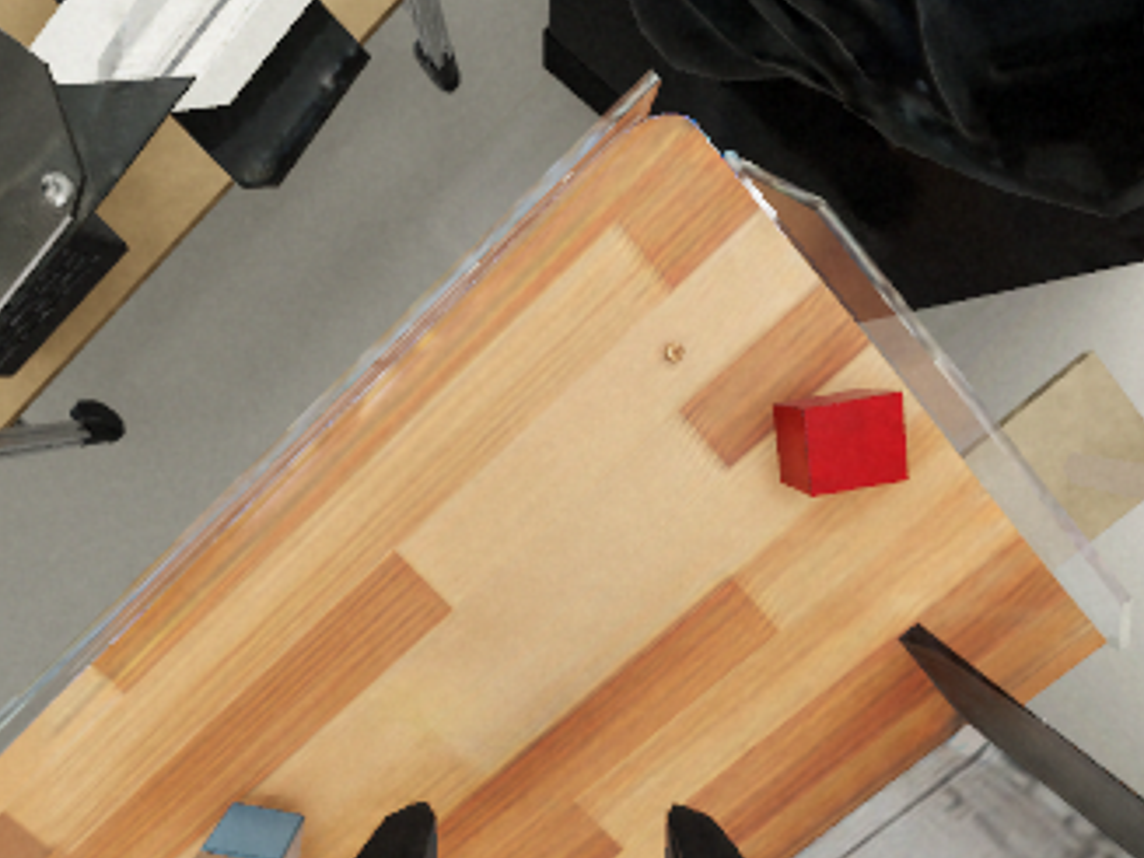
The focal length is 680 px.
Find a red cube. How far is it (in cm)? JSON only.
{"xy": [809, 432], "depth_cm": 21.3}
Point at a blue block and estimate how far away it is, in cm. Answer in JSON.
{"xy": [264, 838], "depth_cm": 25.4}
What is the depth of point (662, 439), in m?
0.242
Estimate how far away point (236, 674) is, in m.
0.260
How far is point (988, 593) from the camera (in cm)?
25.4
